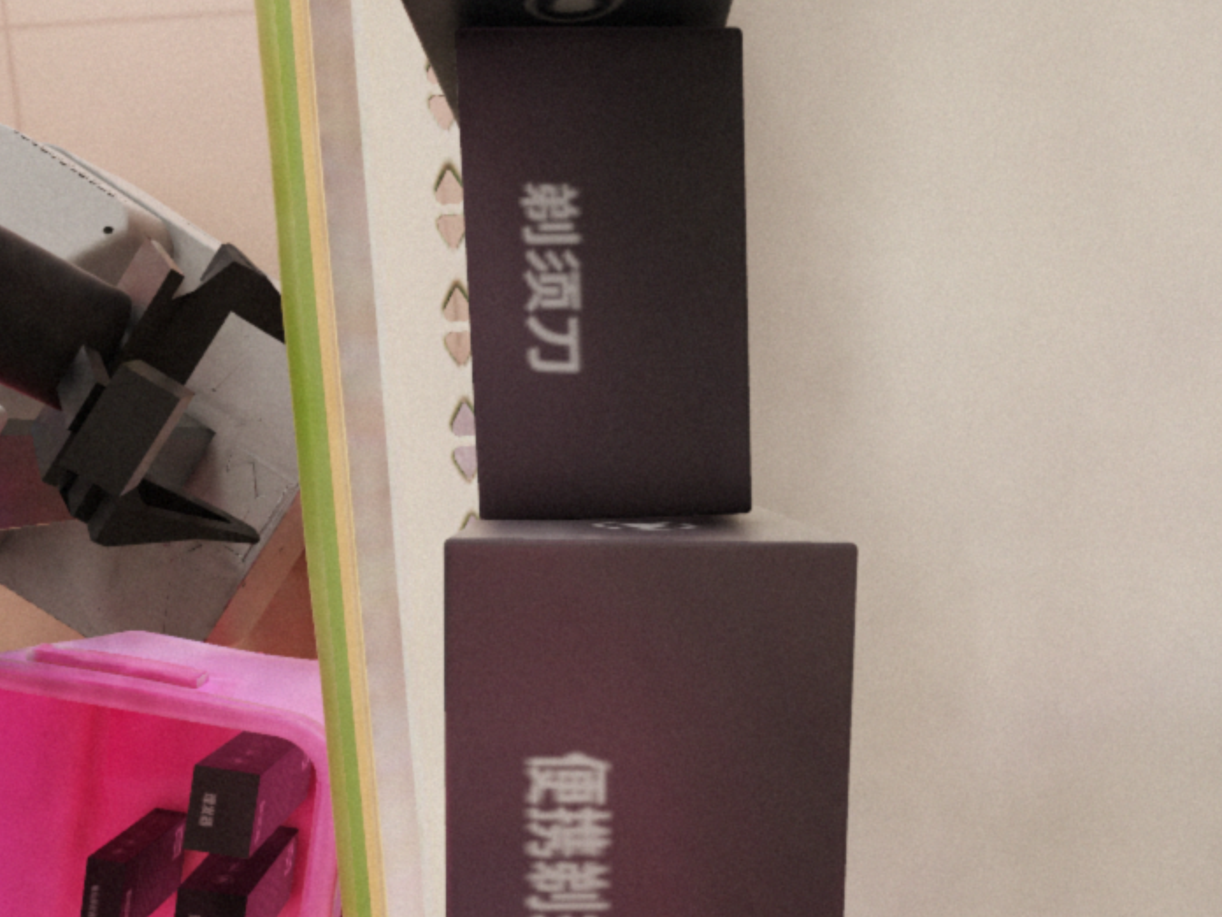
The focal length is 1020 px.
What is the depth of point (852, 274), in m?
0.222
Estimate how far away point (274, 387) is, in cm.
125.7
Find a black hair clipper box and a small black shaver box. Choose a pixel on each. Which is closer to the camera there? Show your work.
Black hair clipper box: pixel (234, 817), depth ≈ 94.9 cm
Small black shaver box: pixel (620, 227), depth ≈ 12.6 cm
Compare the depths: 12.6 < 94.9
Answer: small black shaver box
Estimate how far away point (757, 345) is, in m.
0.223
